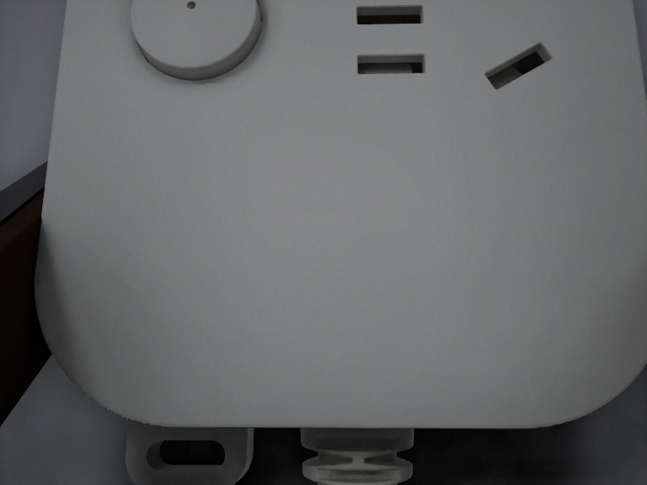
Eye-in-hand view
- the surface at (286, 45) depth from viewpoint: 7 cm
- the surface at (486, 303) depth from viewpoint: 6 cm
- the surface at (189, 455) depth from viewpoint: 9 cm
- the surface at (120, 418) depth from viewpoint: 9 cm
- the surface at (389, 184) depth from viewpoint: 6 cm
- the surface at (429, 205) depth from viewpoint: 6 cm
